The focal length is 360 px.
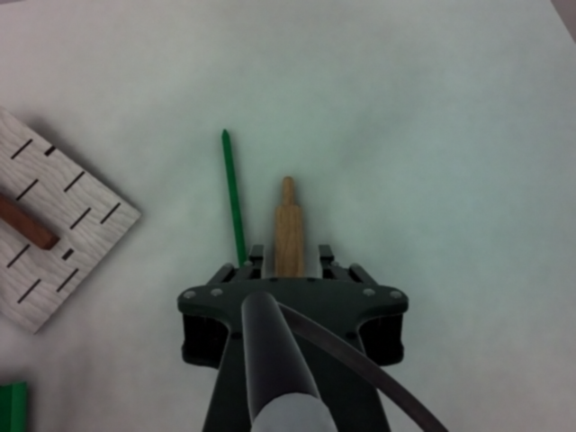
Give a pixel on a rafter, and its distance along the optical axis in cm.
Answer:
(286, 247), 22.2 cm

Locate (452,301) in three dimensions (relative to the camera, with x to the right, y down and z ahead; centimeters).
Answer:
(10.4, 5.4, 22.5)

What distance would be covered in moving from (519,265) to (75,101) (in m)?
0.34

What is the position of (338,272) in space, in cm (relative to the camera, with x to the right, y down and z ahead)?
(2.5, 2.7, 17.3)

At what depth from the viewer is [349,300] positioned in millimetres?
134

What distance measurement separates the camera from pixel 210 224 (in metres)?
0.24

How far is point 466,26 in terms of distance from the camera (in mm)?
292

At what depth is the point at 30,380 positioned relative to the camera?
212 mm

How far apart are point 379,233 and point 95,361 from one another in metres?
0.19

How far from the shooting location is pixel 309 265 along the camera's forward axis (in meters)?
0.23

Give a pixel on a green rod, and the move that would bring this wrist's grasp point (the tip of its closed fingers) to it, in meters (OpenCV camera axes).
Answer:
(232, 197), offset (-0.039, -0.038, 0.031)

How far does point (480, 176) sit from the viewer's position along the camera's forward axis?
0.25m

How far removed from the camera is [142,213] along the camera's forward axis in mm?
243

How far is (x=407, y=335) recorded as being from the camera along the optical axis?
0.717ft

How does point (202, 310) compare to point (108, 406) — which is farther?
point (108, 406)

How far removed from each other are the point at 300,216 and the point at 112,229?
0.12m

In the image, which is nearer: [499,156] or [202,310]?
[202,310]

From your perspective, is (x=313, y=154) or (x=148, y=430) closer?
(x=148, y=430)

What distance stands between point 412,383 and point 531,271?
0.11m
